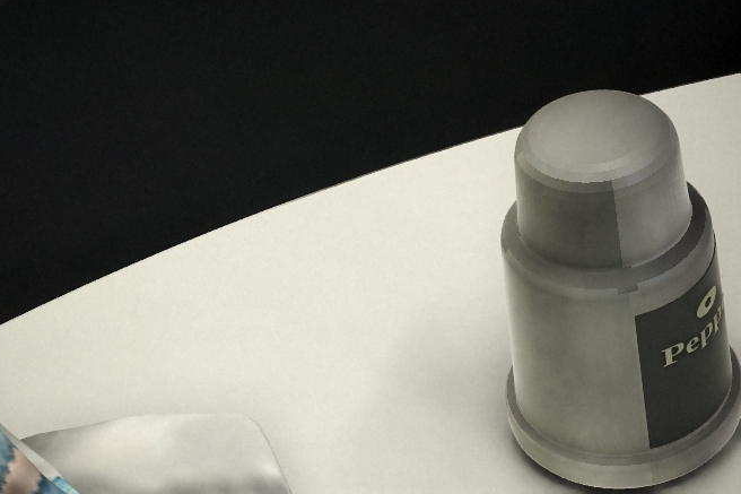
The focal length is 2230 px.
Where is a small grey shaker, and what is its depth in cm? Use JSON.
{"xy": [635, 396], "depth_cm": 40.3}
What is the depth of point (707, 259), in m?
0.397
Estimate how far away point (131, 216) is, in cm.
86.6
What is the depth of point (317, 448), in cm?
43.9
